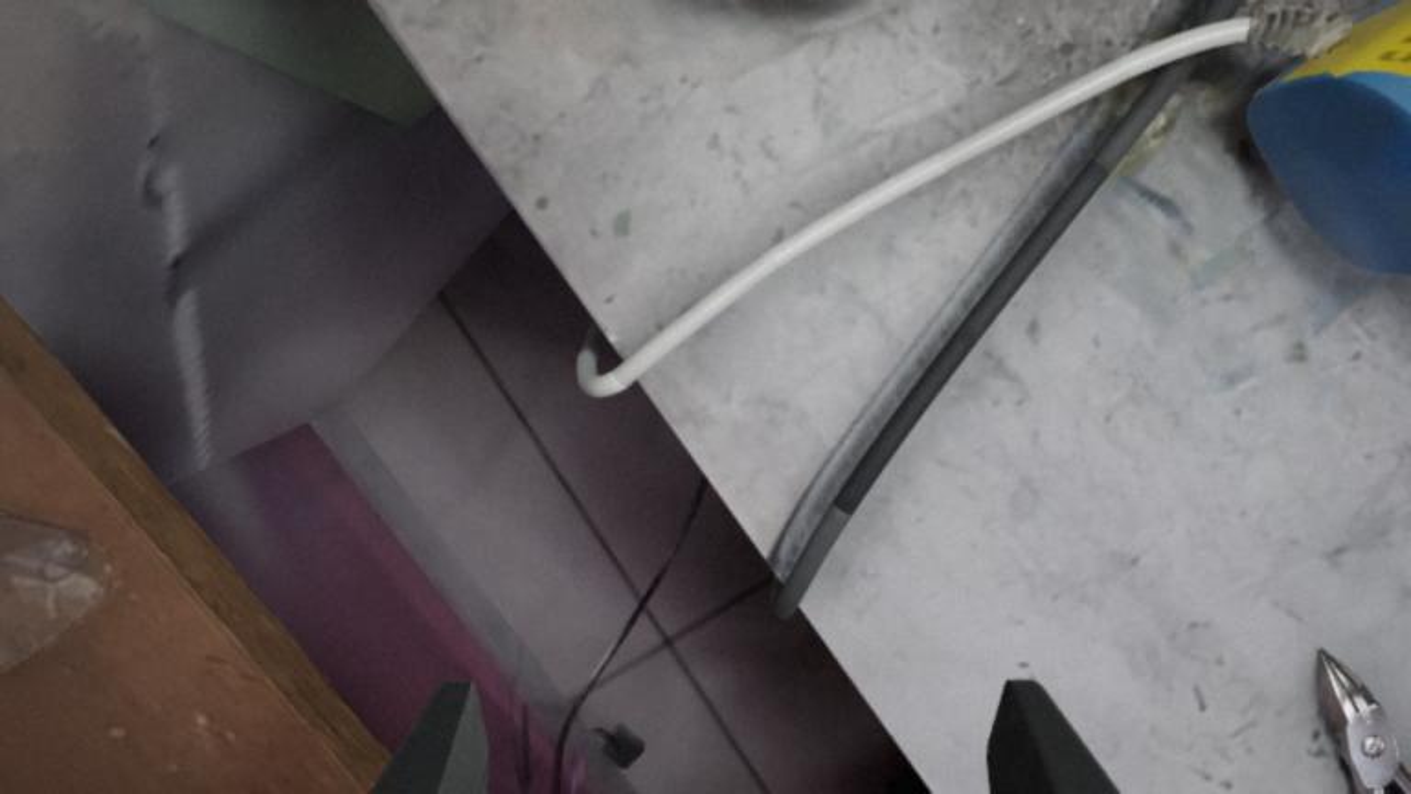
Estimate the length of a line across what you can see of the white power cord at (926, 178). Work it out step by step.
Physical span ≈ 12.1 cm
Opposite edges: (576, 375), (1196, 27)
Span in pixels = √((1196 − 576)² + (375 − 27)²) = 711 px
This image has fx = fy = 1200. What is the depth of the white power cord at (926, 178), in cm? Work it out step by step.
Depth = focal length × physical span ÷ span in pixels = 1200 × 12.1 ÷ 711 = 20.4 cm
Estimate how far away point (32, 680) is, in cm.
24.8
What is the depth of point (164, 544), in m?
0.25
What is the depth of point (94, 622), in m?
0.25
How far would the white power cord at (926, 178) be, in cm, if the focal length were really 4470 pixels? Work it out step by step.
Depth = focal length × physical span ÷ span in pixels = 4470 × 12.1 ÷ 711 = 76.1 cm
